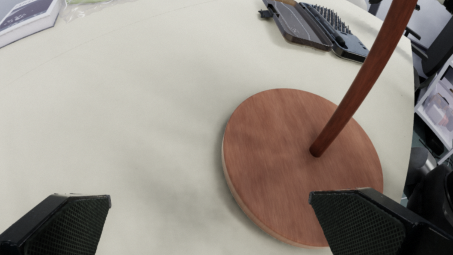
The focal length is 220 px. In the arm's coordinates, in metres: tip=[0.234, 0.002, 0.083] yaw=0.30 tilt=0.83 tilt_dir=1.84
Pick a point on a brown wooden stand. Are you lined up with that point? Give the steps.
Brown wooden stand: at (284, 143)
Where the gripper would land if it went straight down: (205, 229)
Error right in the image ≈ 0.059 m
Error up in the image ≈ 0.056 m
Image right, in the arm's axes = (cos(yaw), sin(yaw)) = (cos(0.30), sin(0.30)) = (0.955, 0.296)
Image up, in the arm's axes = (-sin(yaw), cos(yaw)) = (-0.296, 0.955)
Move = error right × image right + error up × image up = 0.059 × (0.955, 0.296) + 0.056 × (-0.296, 0.955) = (0.040, 0.071) m
Target = tip + move = (0.234, 0.002) + (0.040, 0.071) = (0.274, 0.073) m
Length of the move = √(0.040² + 0.071²) = 0.081 m
Lined up (within 0.02 m)? 0.081 ≥ 0.02, so no
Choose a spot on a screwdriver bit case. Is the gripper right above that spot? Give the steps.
Screwdriver bit case: at (309, 27)
Where the gripper would land if it went straight down: (205, 229)
Error right in the image ≈ 0.191 m
Error up in the image ≈ 0.305 m
Image right, in the arm's axes = (cos(yaw), sin(yaw)) = (cos(0.30), sin(0.30)) = (0.955, 0.296)
Image up, in the arm's axes = (-sin(yaw), cos(yaw)) = (-0.296, 0.955)
Move = error right × image right + error up × image up = 0.191 × (0.955, 0.296) + 0.305 × (-0.296, 0.955) = (0.092, 0.348) m
Target = tip + move = (0.234, 0.002) + (0.092, 0.348) = (0.326, 0.350) m
Length of the move = √(0.092² + 0.348²) = 0.360 m
Lined up (within 0.02 m)? 0.360 ≥ 0.02, so no
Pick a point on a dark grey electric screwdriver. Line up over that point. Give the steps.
Dark grey electric screwdriver: at (330, 28)
Where the gripper would land if it went straight down: (205, 229)
Error right in the image ≈ 0.212 m
Error up in the image ≈ 0.275 m
Image right, in the arm's axes = (cos(yaw), sin(yaw)) = (cos(0.30), sin(0.30)) = (0.955, 0.296)
Image up, in the arm's axes = (-sin(yaw), cos(yaw)) = (-0.296, 0.955)
Move = error right × image right + error up × image up = 0.212 × (0.955, 0.296) + 0.275 × (-0.296, 0.955) = (0.121, 0.325) m
Target = tip + move = (0.234, 0.002) + (0.121, 0.325) = (0.355, 0.327) m
Length of the move = √(0.121² + 0.325²) = 0.347 m
Lined up to begin with (within 0.02 m)? 0.347 ≥ 0.02, so no
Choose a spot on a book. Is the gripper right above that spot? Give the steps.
Book: at (40, 20)
Where the gripper would land if it went straight down: (205, 229)
Error right in the image ≈ -0.284 m
Error up in the image ≈ 0.298 m
Image right, in the arm's axes = (cos(yaw), sin(yaw)) = (cos(0.30), sin(0.30)) = (0.955, 0.296)
Image up, in the arm's axes = (-sin(yaw), cos(yaw)) = (-0.296, 0.955)
Move = error right × image right + error up × image up = -0.284 × (0.955, 0.296) + 0.298 × (-0.296, 0.955) = (-0.359, 0.201) m
Target = tip + move = (0.234, 0.002) + (-0.359, 0.201) = (-0.125, 0.203) m
Length of the move = √((-0.359)² + 0.201²) = 0.411 m
Lined up (within 0.02 m)? 0.411 ≥ 0.02, so no
